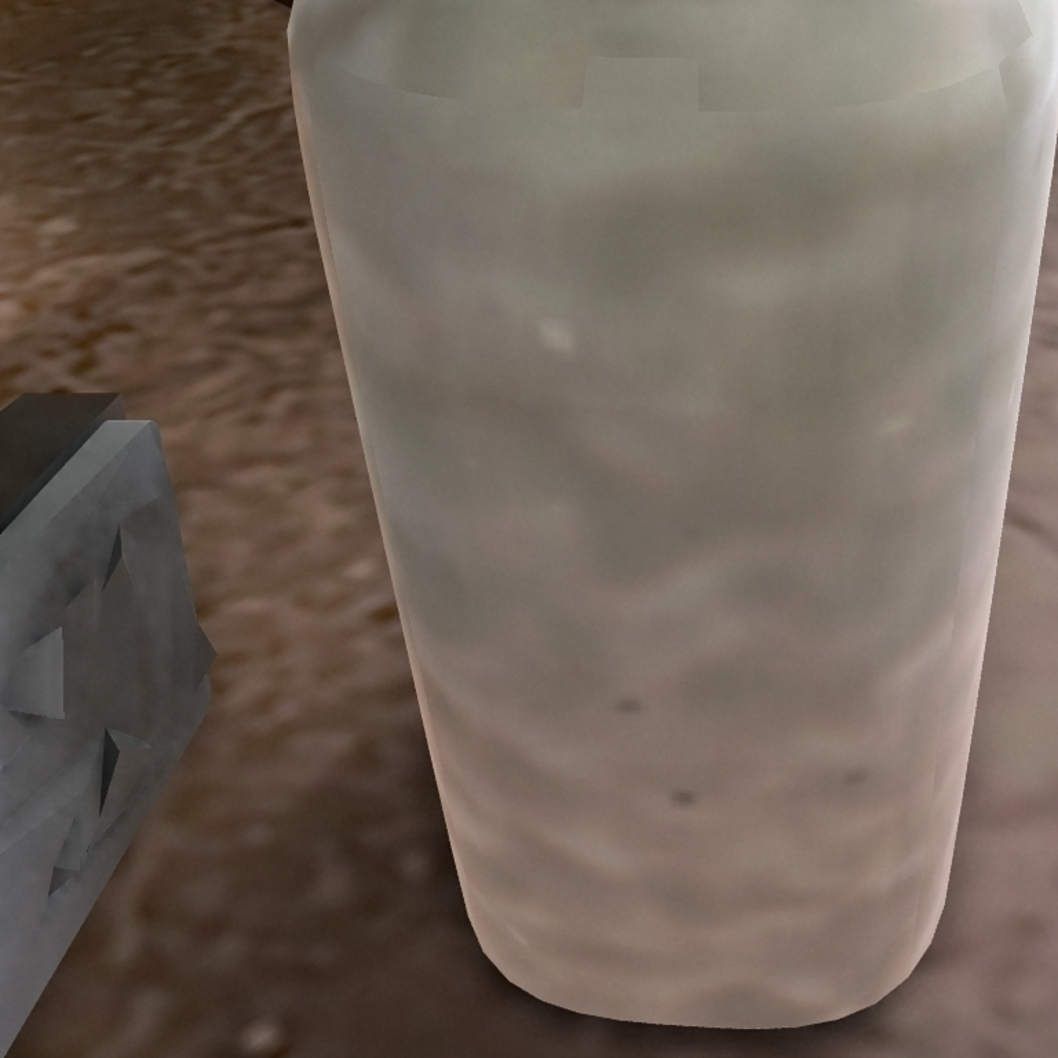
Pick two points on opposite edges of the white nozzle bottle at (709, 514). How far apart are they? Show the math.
Actual span ≈ 2.3 cm
Edges: (377, 514), (1004, 514)
Span in the image = 1004 - 377 = 627 px
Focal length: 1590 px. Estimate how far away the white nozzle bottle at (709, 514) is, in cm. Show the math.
Depth = focal length * actual span / span in the image = 1590 * 2.3 / 627 = 5.8 cm
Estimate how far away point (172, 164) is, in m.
0.142
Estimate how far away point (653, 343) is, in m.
0.048
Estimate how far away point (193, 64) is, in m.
0.157
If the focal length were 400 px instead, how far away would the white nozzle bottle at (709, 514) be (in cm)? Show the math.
Depth = focal length * actual span / span in the image = 400 * 2.3 / 627 = 1.5 cm
